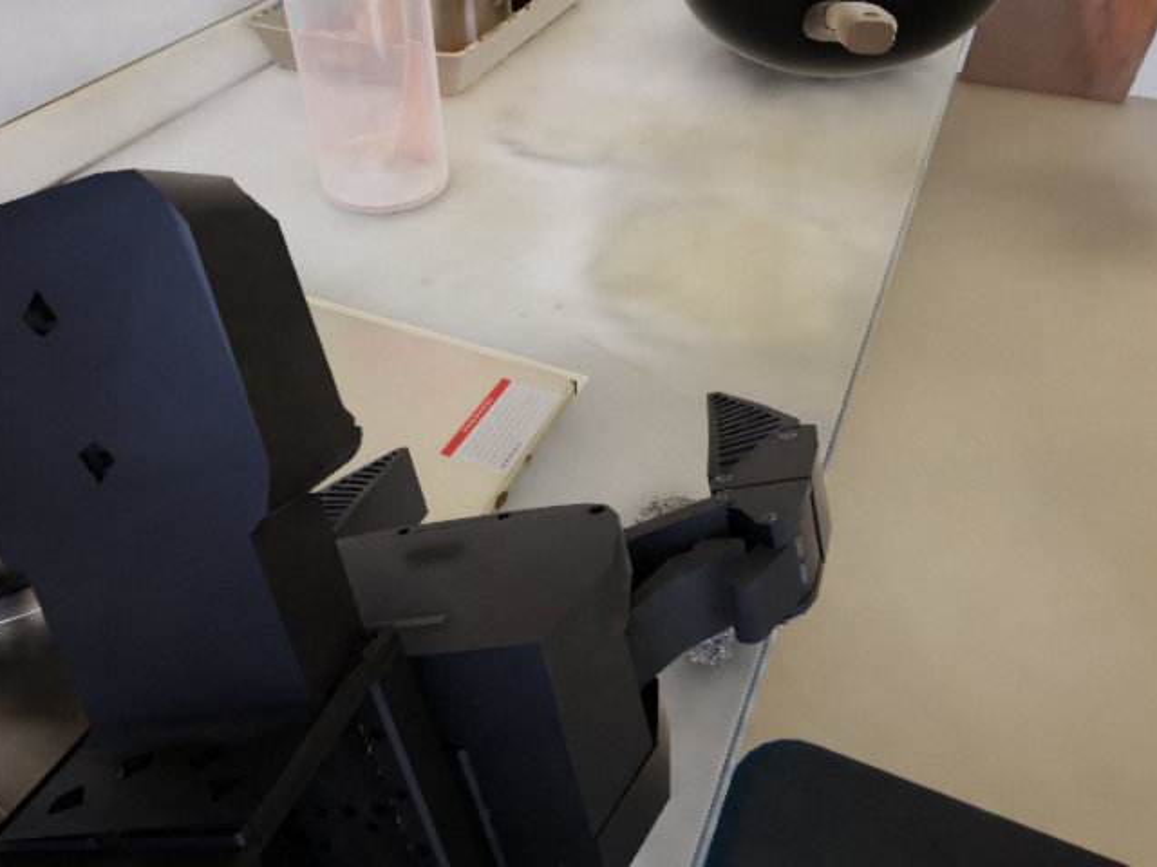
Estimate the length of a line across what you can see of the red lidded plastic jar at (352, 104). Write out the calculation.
Real span ≈ 9.5 cm
Endpoints: (307, 109), (438, 95)
Span in pixels = sqrt((438 - 307)^2 + (109 - 95)^2) = 132 px
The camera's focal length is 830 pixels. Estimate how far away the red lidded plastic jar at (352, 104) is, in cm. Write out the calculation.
Distance from the camera = focal length * real span / span in pixels = 830 * 9.5 / 132 = 59.7 cm
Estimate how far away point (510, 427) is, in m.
0.45
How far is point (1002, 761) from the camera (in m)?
1.09
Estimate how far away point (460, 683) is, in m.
0.14
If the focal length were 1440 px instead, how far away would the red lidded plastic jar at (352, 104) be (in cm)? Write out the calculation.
Distance from the camera = focal length * real span / span in pixels = 1440 * 9.5 / 132 = 103.6 cm
